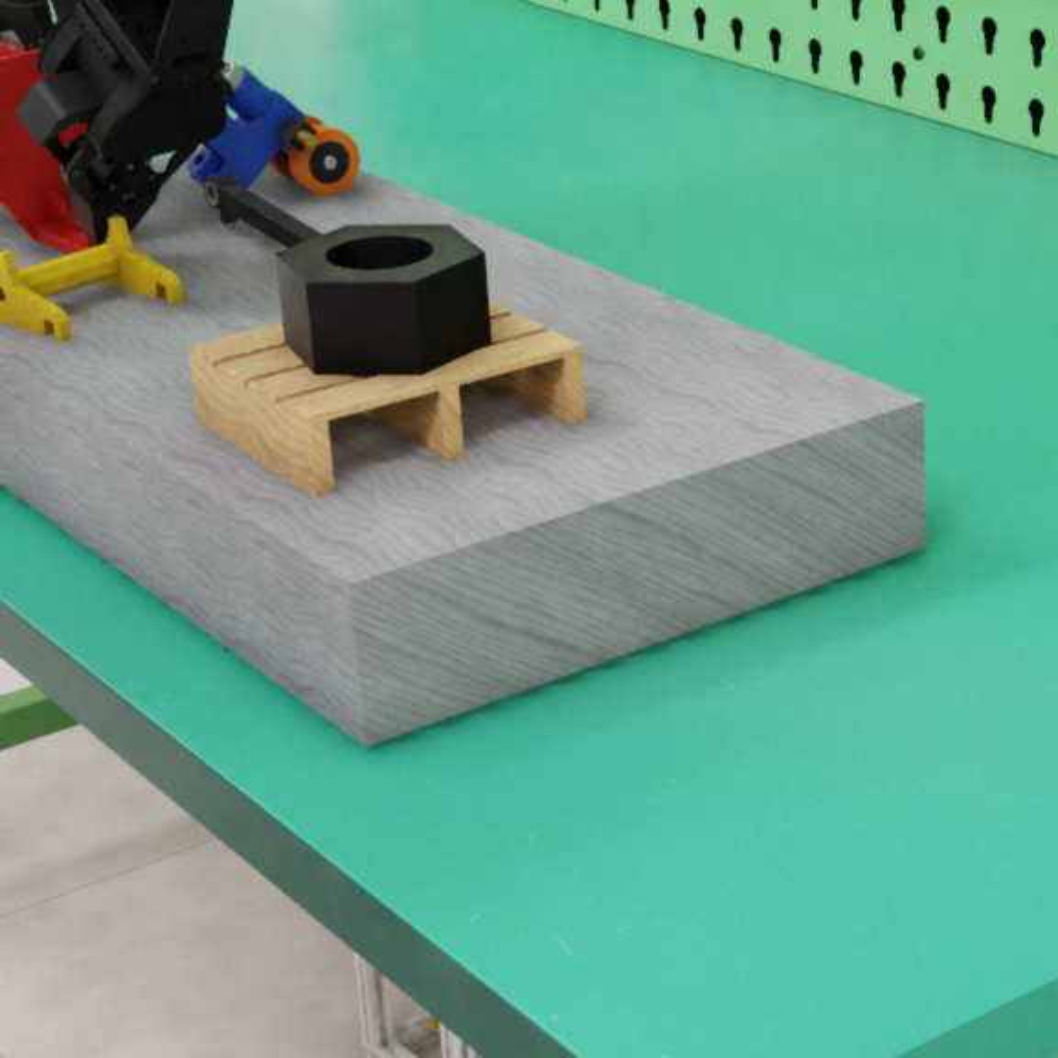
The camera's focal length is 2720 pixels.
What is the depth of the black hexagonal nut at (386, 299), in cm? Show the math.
True size ≈ 9.6 cm
Edges: (279, 299), (488, 299)
Size in the image = 488 − 279 = 209 px
Depth = focal length × true size / size in the image = 2720 × 9.6 / 209 = 124.9 cm
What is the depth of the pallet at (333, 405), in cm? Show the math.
True size ≈ 18.2 cm
Edges: (198, 421), (583, 378)
Size in the image = √((583 − 198)² + (421 − 378)²) = 387 px
Depth = focal length × true size / size in the image = 2720 × 18.2 / 387 = 127.9 cm
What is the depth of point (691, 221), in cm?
181.5
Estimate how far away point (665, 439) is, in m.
1.243
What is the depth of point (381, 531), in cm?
115.9
